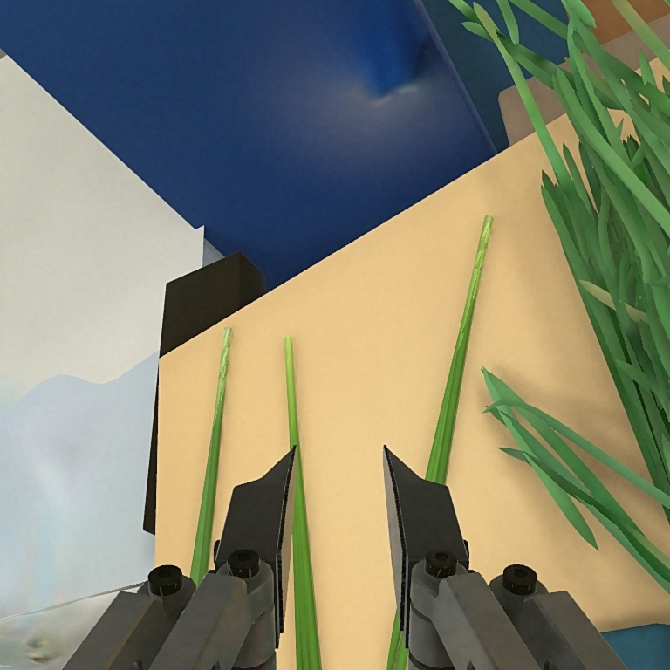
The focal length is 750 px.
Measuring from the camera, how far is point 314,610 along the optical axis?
0.316 metres

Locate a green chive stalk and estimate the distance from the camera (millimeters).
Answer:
(304, 659), 305 millimeters

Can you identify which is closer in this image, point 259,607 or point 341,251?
point 259,607

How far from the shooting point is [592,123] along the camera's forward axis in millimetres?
305

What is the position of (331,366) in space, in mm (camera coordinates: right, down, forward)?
(-2, 16, 379)

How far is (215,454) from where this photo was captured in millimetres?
384

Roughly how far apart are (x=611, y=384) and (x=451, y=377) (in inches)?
2.68

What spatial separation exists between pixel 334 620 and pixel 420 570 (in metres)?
0.197

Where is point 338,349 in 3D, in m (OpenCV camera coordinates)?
(0.002, 0.007, 0.382)

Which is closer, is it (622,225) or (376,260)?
(622,225)

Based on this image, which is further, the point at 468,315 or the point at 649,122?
the point at 468,315

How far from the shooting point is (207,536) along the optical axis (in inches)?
14.24

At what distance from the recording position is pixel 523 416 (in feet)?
0.978

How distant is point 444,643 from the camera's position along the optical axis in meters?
0.120

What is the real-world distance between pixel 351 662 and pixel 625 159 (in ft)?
0.735

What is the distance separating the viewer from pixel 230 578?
4.60 inches

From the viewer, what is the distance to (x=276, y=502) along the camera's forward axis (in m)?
0.153

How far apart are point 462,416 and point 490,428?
15mm
